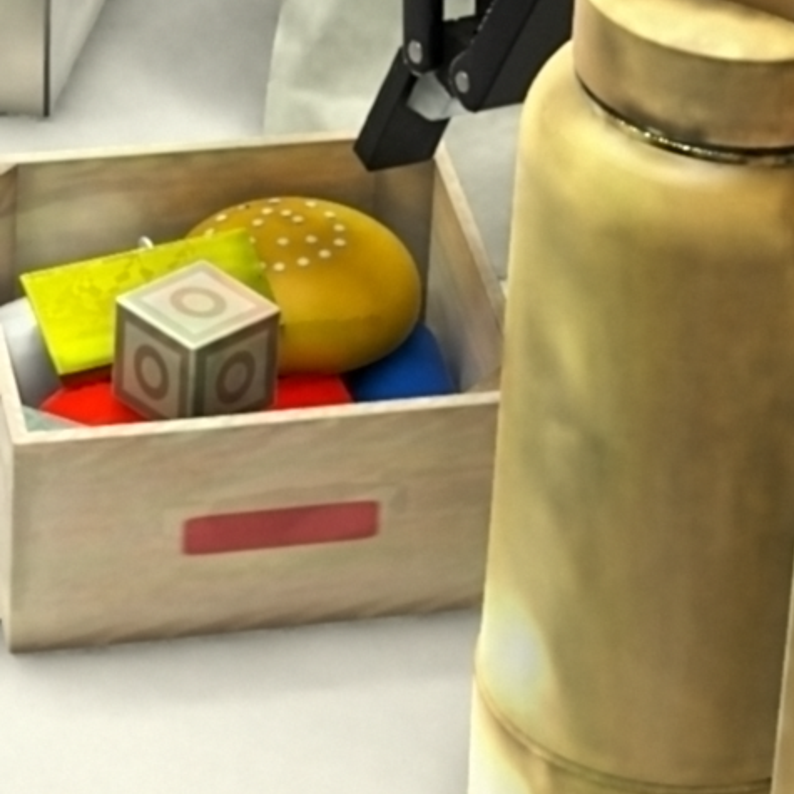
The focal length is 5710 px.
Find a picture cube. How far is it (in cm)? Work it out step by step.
Location: (229, 366)
Edges: (114, 339), (278, 345)
Apparent span = sqrt((278 - 114)**2 + (345 - 339)**2) = 164 px
True span ~ 4.0 cm
Distance from the camera = focal length * true span / apparent span = 5710 * 4.0 / 164 = 139.3 cm
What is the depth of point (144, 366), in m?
1.398
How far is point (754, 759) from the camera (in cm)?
129.7
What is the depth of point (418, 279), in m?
1.477
